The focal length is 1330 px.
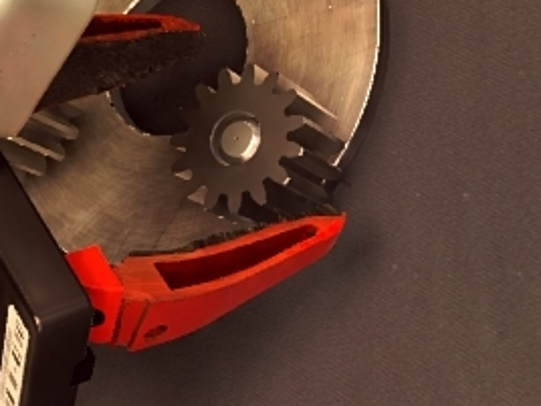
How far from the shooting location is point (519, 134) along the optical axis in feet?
1.19

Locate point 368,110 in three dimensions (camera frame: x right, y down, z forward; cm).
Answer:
(2.8, -2.7, 38.0)

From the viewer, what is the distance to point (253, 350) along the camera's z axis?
386 mm

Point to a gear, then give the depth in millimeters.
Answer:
(210,182), 364 millimeters

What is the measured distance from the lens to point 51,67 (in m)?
0.27

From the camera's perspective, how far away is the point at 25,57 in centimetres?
26.6

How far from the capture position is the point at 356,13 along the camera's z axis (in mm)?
386

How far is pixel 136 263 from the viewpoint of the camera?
30.9cm

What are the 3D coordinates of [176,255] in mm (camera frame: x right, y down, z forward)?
(-22, 12, 317)

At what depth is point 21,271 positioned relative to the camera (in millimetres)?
286

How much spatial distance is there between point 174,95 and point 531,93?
0.12 meters

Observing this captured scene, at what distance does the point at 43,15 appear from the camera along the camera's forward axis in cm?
25.9
